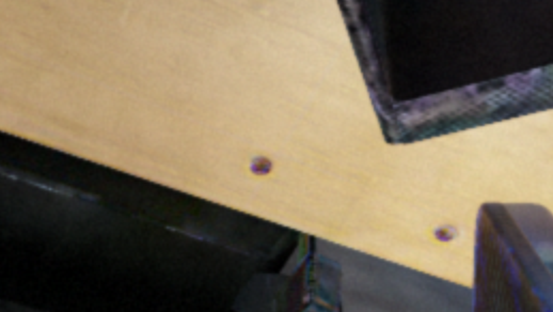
**Along the viewing direction, how far away is the point at (319,30)?
Options: 146 mm | 232 mm | 368 mm | 92 mm**
368 mm

**Tell me how far into the scene the point at (545,214) sits, measured from the camera.
Options: 93 mm | 171 mm**
93 mm

**Quick check: how far is the point at (366,135) from the point at (381,33)?
Options: 164 mm | 357 mm | 776 mm | 1688 mm**
164 mm

**Camera-to-point at (366,135) range?
Options: 395 mm | 750 mm**
395 mm

**What's the z-distance of the point at (381,229) from the camera?
Options: 424 mm | 913 mm**
424 mm

